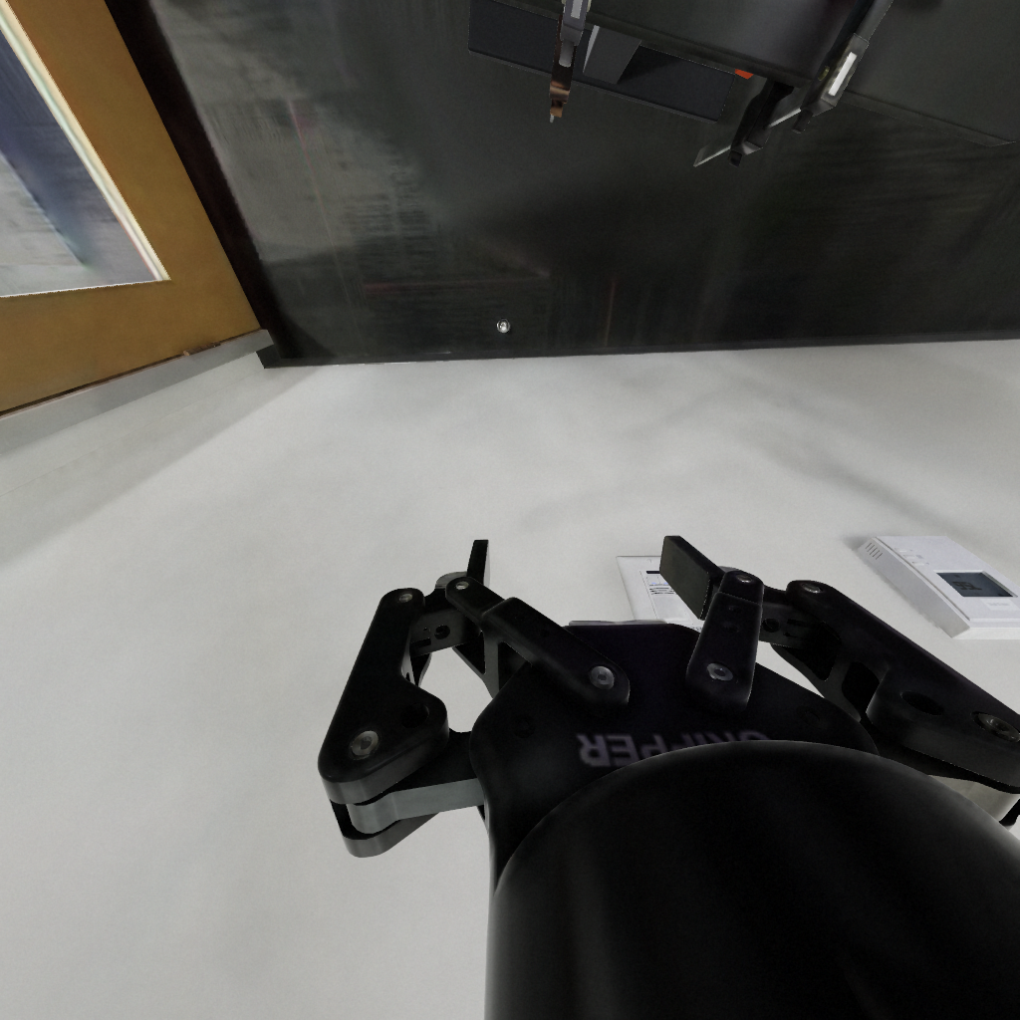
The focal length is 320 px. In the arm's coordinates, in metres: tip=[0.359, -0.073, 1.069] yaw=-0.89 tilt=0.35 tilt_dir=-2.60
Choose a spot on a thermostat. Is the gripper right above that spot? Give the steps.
Thermostat: at (970, 603)
Spot straight below the gripper: (531, 291)
Error right in the image ~ 0.405 m
Error up in the image ~ -0.147 m
Image right, in the arm's axes = (cos(yaw), sin(yaw)) = (cos(-0.89), sin(-0.89)) = (0.629, -0.777)
Image up, in the arm's axes = (-sin(yaw), cos(yaw)) = (0.777, 0.629)
Move = error right * image right + error up * image up = 0.405 * (0.629, -0.777) + (-0.147) * (0.777, 0.629) = (0.141, -0.407) m
New position = tip + move = (0.359, -0.073) + (0.141, -0.407) = (0.500, -0.480) m
Length of the move = sqrt(0.141**2 + (-0.407)**2) = 0.431 m
Lined up (within 0.02 m)? 0.431 >= 0.02, so no
